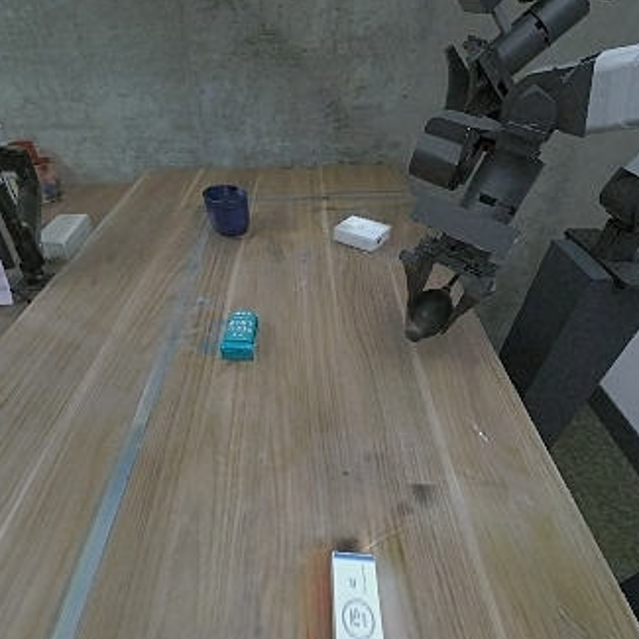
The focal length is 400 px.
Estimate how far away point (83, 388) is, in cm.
52.8
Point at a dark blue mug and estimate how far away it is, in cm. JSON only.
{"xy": [219, 197], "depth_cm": 85.7}
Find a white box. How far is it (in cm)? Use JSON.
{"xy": [352, 231], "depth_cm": 77.0}
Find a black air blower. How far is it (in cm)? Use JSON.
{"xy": [423, 327], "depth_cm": 47.2}
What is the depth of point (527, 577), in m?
0.345
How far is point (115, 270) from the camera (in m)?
0.752
